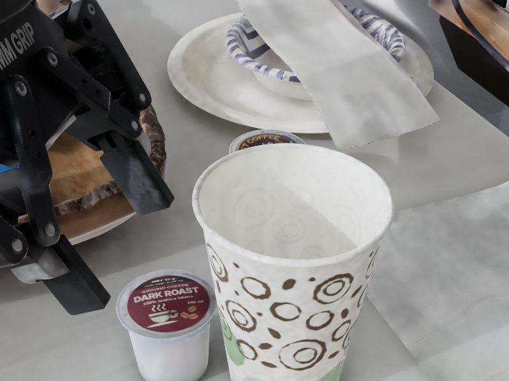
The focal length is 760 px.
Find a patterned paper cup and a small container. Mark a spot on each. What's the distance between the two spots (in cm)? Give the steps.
Patterned paper cup: at (262, 238), depth ≈ 39.1 cm
Small container: at (152, 308), depth ≈ 37.3 cm
Gap in the image plane ≈ 6.3 cm
Depth gap = 39.1 - 37.3 = 1.8 cm
Straight-line distance = sqrt(gap in the image plane^2 + depth gap^2) = sqrt(6.3^2 + 1.8^2) = 6.6 cm
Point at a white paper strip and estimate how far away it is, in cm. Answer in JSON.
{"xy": [345, 90], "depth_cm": 55.3}
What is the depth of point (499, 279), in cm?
46.6
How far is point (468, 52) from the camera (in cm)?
82.5
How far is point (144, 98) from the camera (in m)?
0.382
